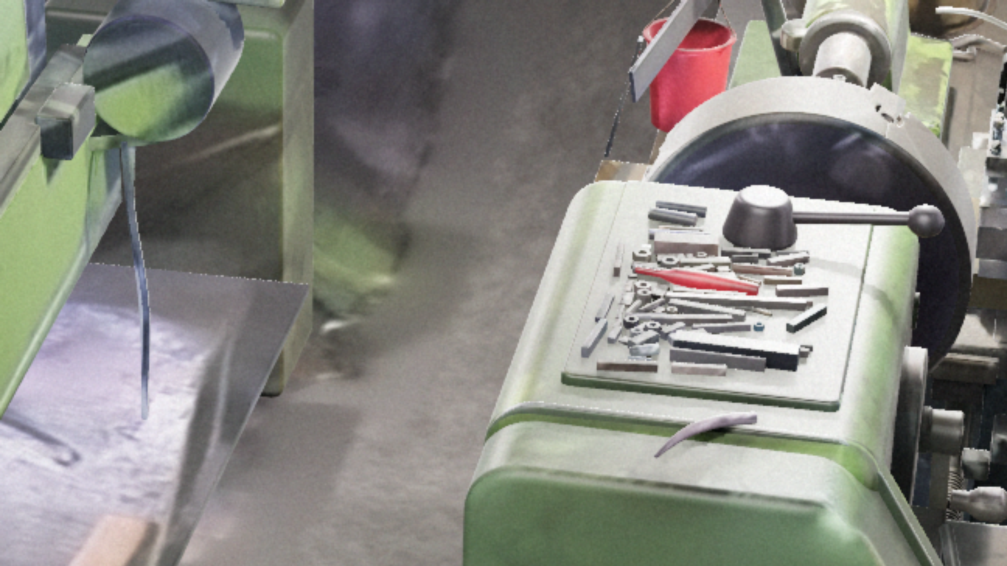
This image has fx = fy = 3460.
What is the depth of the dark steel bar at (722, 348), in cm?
343.3
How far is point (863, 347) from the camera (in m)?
3.496
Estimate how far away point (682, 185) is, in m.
3.931
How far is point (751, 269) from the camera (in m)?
3.595
